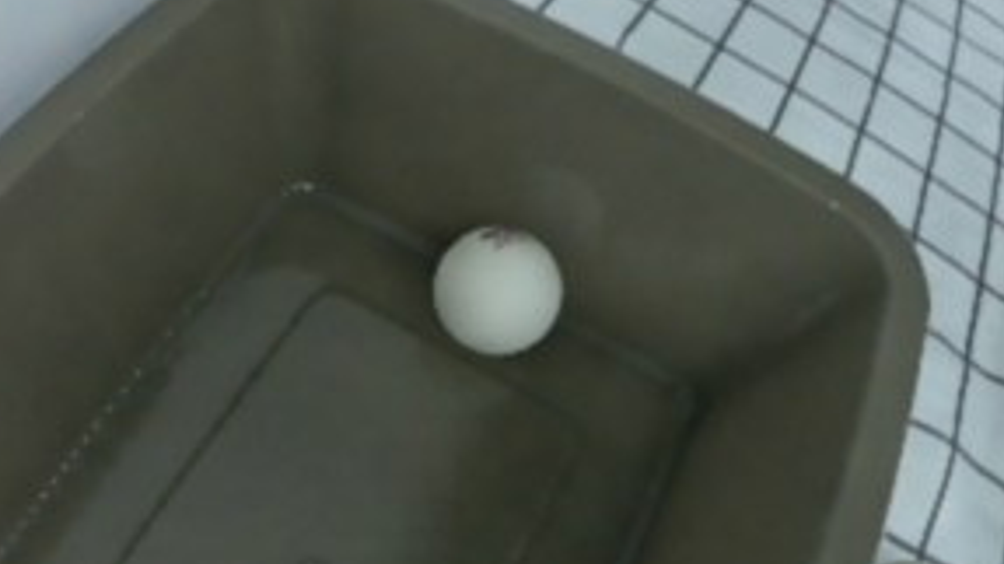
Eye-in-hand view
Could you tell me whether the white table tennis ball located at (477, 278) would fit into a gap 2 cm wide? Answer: no
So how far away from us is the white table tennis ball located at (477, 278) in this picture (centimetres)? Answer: 26.5
